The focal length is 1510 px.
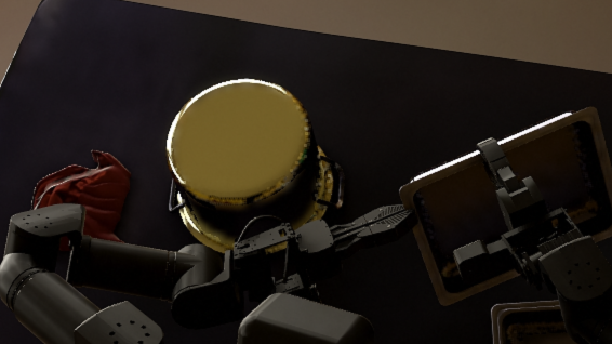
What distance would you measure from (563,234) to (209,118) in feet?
2.315

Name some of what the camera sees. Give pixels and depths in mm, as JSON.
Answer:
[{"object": "large cooking pot", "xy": [222, 137], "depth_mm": 2515}]

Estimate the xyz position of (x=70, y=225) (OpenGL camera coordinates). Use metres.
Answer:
(-0.342, -0.078, -2.196)

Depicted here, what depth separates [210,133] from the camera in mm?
2524

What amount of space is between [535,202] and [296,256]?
0.369 m

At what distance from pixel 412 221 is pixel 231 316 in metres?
0.311

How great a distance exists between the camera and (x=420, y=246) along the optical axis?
2.344 m

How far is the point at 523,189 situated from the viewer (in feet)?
7.054

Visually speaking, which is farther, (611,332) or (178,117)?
(178,117)

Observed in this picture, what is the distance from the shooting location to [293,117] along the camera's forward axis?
2.516 metres

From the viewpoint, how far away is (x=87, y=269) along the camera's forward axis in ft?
7.290

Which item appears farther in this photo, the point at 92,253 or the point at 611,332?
the point at 92,253

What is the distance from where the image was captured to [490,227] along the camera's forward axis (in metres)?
2.425

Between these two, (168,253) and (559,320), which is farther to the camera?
(559,320)

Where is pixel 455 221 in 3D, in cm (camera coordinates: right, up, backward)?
(23.7, -7.8, -240.1)

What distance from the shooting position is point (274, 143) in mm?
2494

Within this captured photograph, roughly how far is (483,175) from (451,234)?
0.376ft

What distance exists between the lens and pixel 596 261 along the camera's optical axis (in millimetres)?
1995
